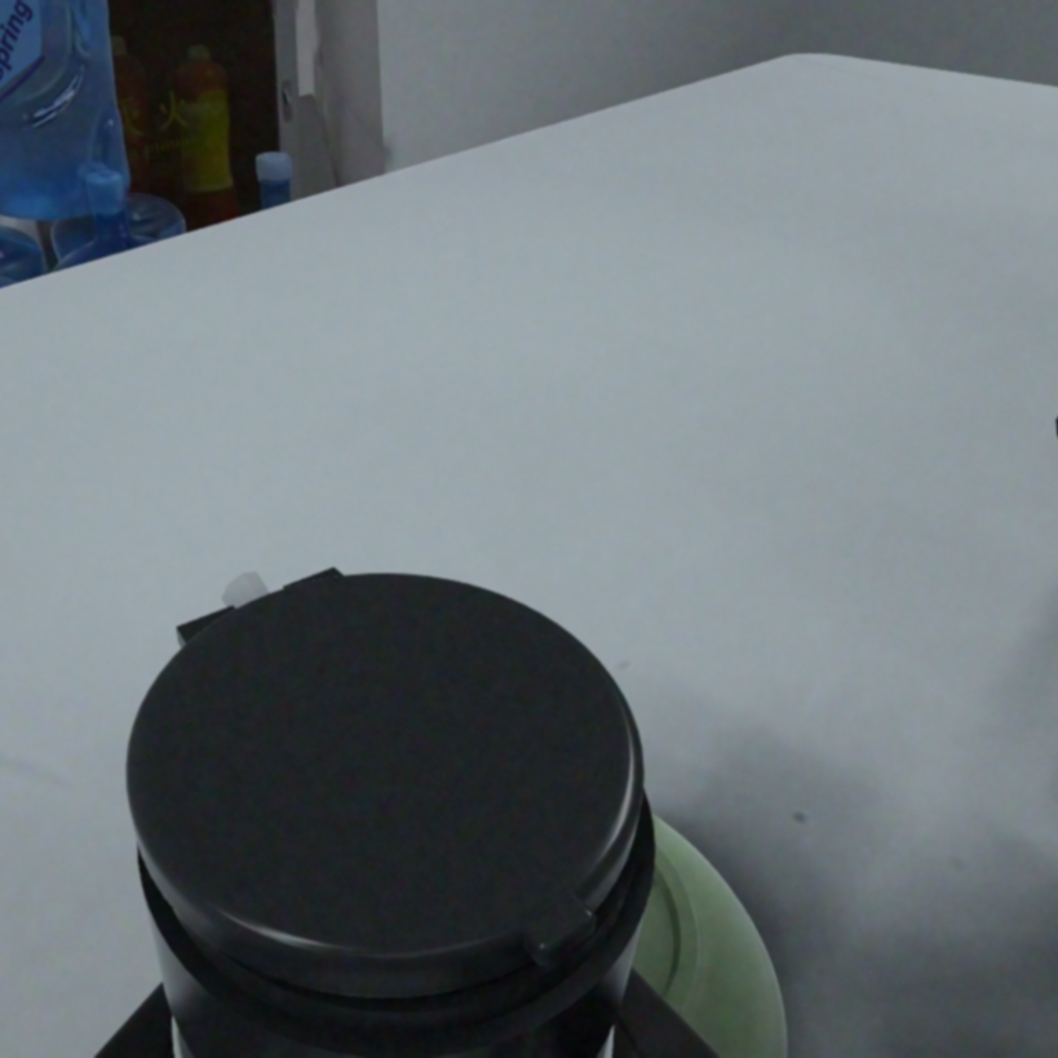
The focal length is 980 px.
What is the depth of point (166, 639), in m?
0.281
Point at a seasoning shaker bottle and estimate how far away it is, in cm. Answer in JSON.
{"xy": [340, 740], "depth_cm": 6.8}
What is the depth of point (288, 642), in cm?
7.7
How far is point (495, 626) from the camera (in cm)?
7.8
